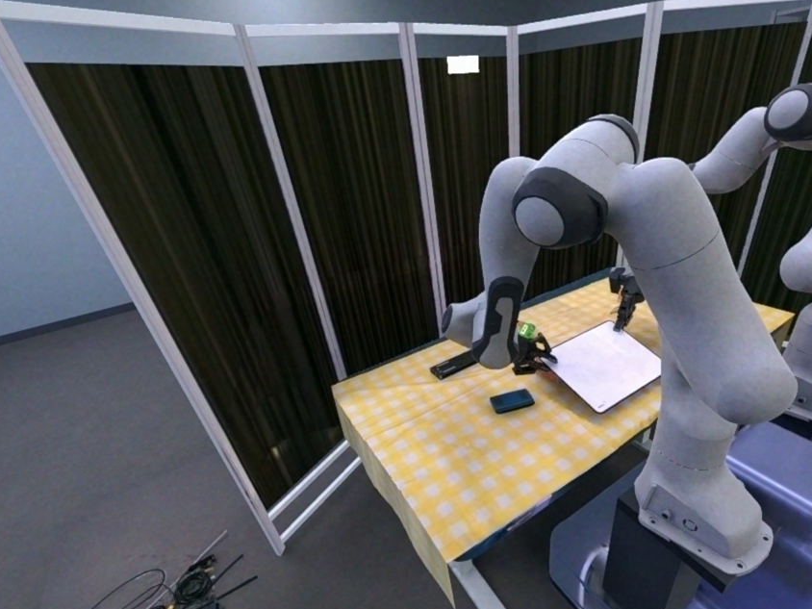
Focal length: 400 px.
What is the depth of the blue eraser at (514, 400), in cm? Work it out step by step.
Physical size ≈ 11.2 cm
Opposite edges: (491, 406), (532, 396)
Apparent size = √((532 − 491)² + (406 − 396)²) = 42 px
Depth = focal length × physical size / apparent size = 400 × 11.2 / 42 = 106.7 cm
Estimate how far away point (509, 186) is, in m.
0.565
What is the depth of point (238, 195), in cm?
116.6
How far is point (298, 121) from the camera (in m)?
1.246
